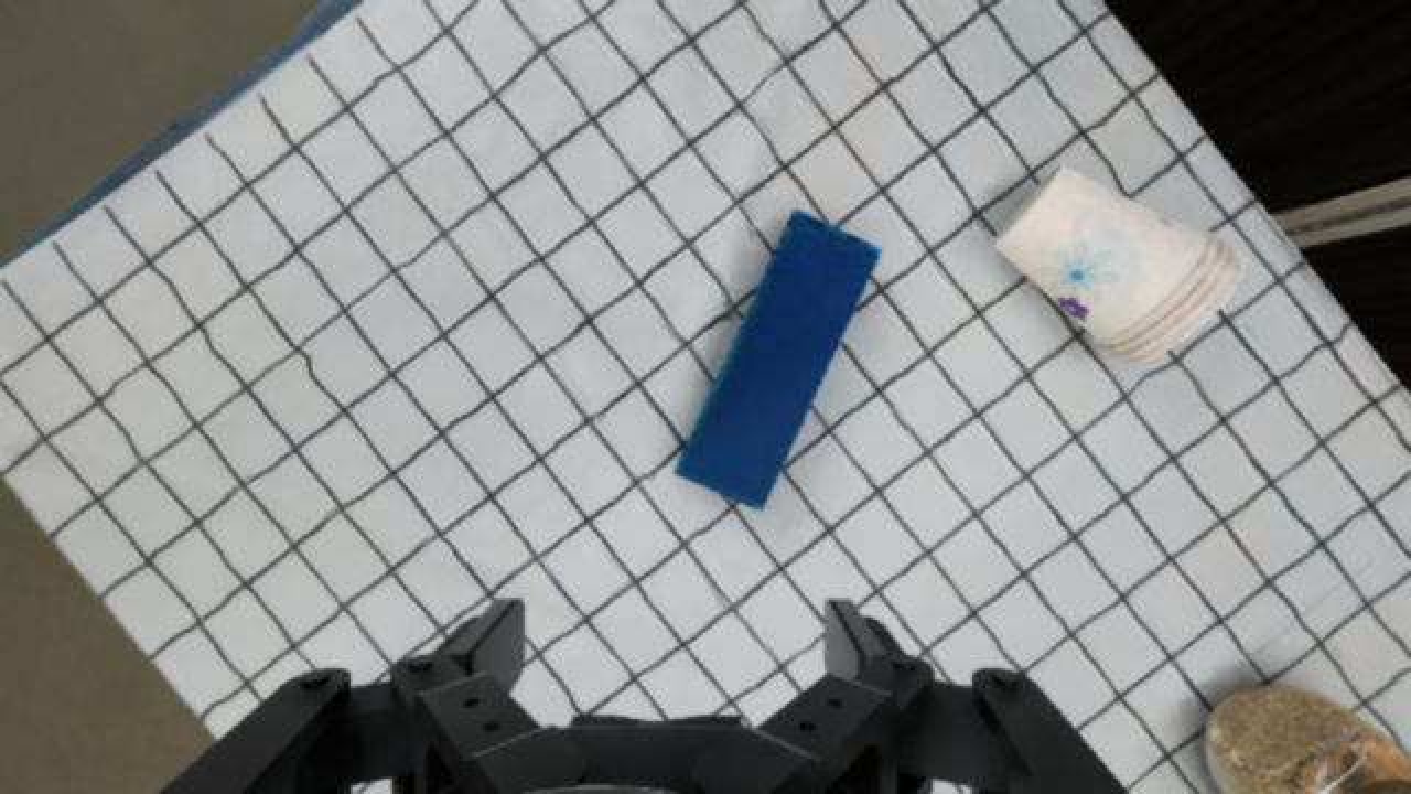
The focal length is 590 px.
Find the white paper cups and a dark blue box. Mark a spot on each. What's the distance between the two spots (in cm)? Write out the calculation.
White paper cups: pixel (1096, 241), depth ≈ 29.6 cm
Dark blue box: pixel (774, 331), depth ≈ 31.9 cm
Offset across the image ≈ 16.5 cm
Depth offset = 31.9 − 29.6 = 2.3 cm
Distance = √(offset across the image² + depth offset²) = √(16.5² + 2.3²) = 16.7 cm
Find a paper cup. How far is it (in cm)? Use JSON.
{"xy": [1202, 298], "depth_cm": 28.2}
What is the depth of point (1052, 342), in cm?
35.4
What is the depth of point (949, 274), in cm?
35.4
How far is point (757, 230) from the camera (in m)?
0.35
